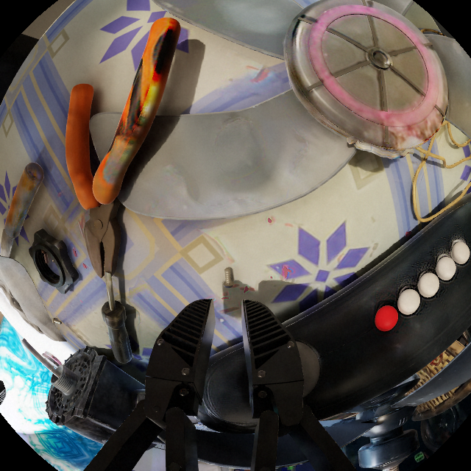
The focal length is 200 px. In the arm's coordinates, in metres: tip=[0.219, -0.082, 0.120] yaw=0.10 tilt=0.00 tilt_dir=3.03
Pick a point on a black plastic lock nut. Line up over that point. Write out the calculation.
Black plastic lock nut: at (58, 246)
Spot straight below the gripper: (229, 283)
Offset right in the image ≈ -0.152 m
Offset up in the image ≈ 0.035 m
Image right, in the arm's axes = (cos(yaw), sin(yaw)) = (cos(0.10), sin(0.10)) = (0.995, 0.100)
Image up, in the arm's axes = (-sin(yaw), cos(yaw)) = (-0.100, 0.995)
Move = offset right × image right + offset up × image up = -0.152 × (0.995, 0.100) + 0.035 × (-0.100, 0.995) = (-0.155, 0.020) m
Goal = tip + move = (0.219, -0.082) + (-0.155, 0.020) = (0.064, -0.062) m
Length of the move = √((-0.155)² + 0.020²) = 0.156 m
Lined up before moving (within 0.02 m)? 0.156 ≥ 0.02, so no
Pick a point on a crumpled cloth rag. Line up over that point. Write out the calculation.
Crumpled cloth rag: at (12, 279)
Spot straight below the gripper: (229, 283)
Offset right in the image ≈ -0.290 m
Offset up in the image ≈ -0.014 m
Image right, in the arm's axes = (cos(yaw), sin(yaw)) = (cos(0.10), sin(0.10)) = (0.995, 0.100)
Image up, in the arm's axes = (-sin(yaw), cos(yaw)) = (-0.100, 0.995)
Move = offset right × image right + offset up × image up = -0.290 × (0.995, 0.100) + (-0.014) × (-0.100, 0.995) = (-0.287, -0.043) m
Goal = tip + move = (0.219, -0.082) + (-0.287, -0.043) = (-0.068, -0.125) m
Length of the move = √((-0.287)² + (-0.043)²) = 0.290 m
Lined up before moving (within 0.02 m)? 0.290 ≥ 0.02, so no
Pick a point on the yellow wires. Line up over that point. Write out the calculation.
Yellow wires: at (428, 153)
Spot straight below the gripper: (229, 283)
Offset right in the image ≈ 0.147 m
Offset up in the image ≈ 0.115 m
Image right, in the arm's axes = (cos(yaw), sin(yaw)) = (cos(0.10), sin(0.10)) = (0.995, 0.100)
Image up, in the arm's axes = (-sin(yaw), cos(yaw)) = (-0.100, 0.995)
Move = offset right × image right + offset up × image up = 0.147 × (0.995, 0.100) + 0.115 × (-0.100, 0.995) = (0.135, 0.129) m
Goal = tip + move = (0.219, -0.082) + (0.135, 0.129) = (0.354, 0.047) m
Length of the move = √(0.135² + 0.129²) = 0.187 m
Lined up before moving (within 0.02 m)? 0.187 ≥ 0.02, so no
